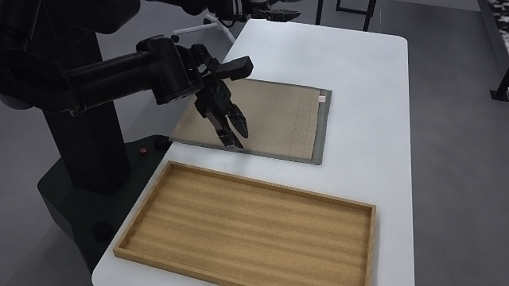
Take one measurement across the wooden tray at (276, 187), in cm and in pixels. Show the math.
Real span ~ 47.4 cm
Edges: (170, 164), (372, 208)
Span in pixels = sqrt((372 - 170)**2 + (208 - 164)**2) = 207 px
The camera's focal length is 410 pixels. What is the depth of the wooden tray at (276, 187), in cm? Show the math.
Depth = focal length * real span / span in pixels = 410 * 47.4 / 207 = 93.9 cm
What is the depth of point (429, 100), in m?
2.613
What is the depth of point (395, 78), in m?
1.321
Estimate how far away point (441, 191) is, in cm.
203.6
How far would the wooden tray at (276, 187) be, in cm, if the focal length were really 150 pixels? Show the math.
Depth = focal length * real span / span in pixels = 150 * 47.4 / 207 = 34.3 cm
